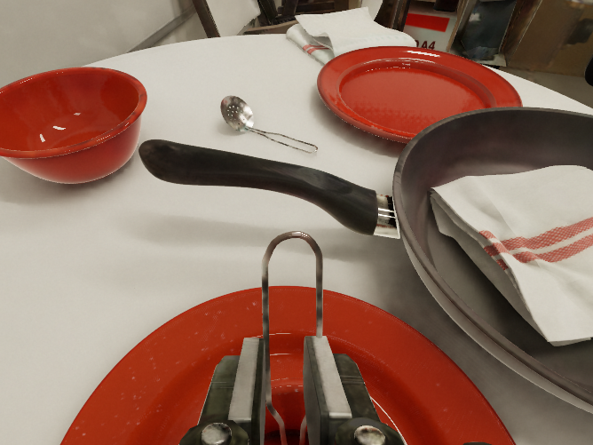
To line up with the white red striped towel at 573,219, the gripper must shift right.
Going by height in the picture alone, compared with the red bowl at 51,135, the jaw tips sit lower.
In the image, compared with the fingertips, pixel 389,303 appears higher.
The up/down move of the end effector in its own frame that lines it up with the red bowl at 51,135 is 10.3 cm up.
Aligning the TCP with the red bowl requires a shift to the left.
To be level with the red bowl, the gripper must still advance 31.2 cm.
